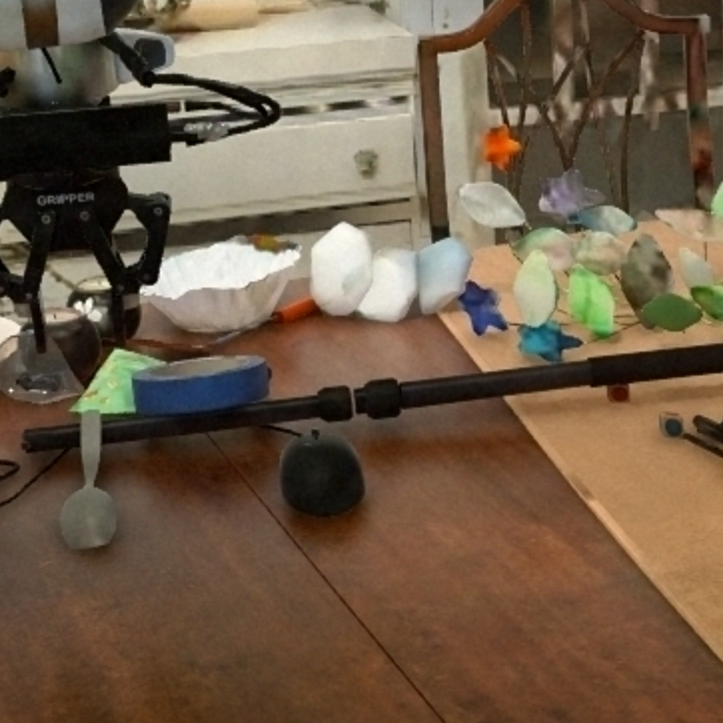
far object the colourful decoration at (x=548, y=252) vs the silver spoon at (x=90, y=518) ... the colourful decoration
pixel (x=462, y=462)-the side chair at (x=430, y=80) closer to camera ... pixel (x=462, y=462)
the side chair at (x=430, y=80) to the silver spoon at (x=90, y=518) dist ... 1.32 m
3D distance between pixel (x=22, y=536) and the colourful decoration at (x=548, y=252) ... 0.62 m
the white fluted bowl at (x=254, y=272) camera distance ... 1.74 m
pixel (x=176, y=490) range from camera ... 1.32 m
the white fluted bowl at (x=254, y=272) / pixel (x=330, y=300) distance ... 0.11 m
